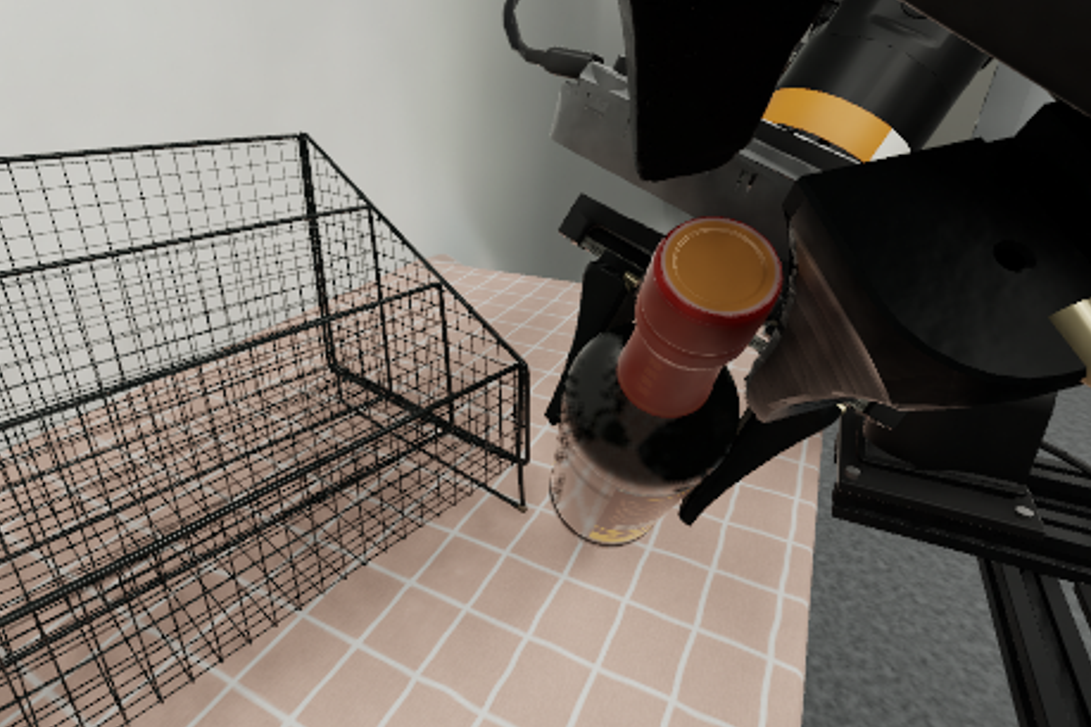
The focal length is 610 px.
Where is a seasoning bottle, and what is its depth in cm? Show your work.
Pixel: (657, 454)
Edges: (561, 409), (704, 477)
Size in pixels = √((704 - 561)² + (477 - 409)²) = 158 px
Real size ≈ 5.2 cm
Depth = focal length · real size / size in pixels = 610 · 5.2 / 158 = 20.1 cm
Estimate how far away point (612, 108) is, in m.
0.180
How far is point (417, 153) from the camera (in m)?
0.904
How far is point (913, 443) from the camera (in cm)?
41.3
